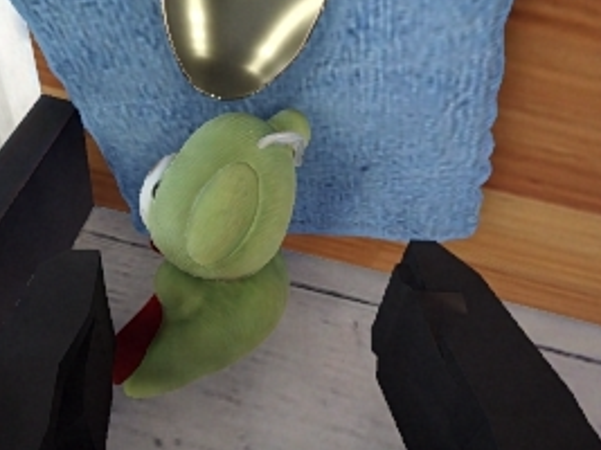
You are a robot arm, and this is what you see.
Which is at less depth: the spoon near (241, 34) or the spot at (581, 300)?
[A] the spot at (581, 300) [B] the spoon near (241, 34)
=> B
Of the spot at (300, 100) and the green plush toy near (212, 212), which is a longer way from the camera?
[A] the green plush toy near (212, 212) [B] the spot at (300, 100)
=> B
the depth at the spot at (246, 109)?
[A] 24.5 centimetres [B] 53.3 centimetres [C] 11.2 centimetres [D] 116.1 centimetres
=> C
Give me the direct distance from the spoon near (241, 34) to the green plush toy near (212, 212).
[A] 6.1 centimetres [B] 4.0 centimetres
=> B
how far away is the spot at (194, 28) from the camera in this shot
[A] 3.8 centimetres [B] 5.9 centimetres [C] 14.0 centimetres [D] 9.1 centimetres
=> D
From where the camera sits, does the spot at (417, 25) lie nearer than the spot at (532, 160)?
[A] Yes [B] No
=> A
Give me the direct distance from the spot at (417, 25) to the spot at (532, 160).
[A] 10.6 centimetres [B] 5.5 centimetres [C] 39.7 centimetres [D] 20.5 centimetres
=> B
